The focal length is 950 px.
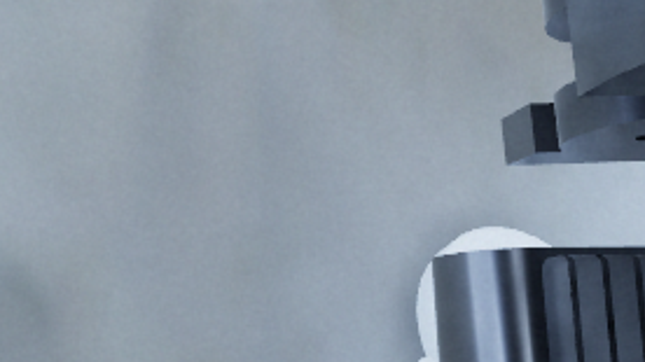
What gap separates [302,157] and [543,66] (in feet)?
0.327

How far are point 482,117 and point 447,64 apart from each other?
1.8 cm

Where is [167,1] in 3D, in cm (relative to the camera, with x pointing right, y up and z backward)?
(-3.5, 4.0, -21.2)

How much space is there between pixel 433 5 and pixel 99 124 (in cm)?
11.4

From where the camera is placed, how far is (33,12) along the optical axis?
0.628 feet

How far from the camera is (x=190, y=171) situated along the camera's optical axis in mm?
189

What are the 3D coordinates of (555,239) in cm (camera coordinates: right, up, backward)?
(5.8, -1.5, -23.5)

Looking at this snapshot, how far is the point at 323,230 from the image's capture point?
0.651 feet

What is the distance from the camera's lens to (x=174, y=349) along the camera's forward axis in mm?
166

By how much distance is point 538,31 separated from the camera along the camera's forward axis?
0.283 m

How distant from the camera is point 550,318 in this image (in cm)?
8.5

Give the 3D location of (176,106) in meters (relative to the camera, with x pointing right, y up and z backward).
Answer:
(-0.030, 0.015, -0.197)

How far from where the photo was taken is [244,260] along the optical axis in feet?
0.603

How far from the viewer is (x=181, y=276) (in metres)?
0.175

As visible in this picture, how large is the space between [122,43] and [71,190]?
0.040m

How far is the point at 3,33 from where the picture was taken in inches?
7.27
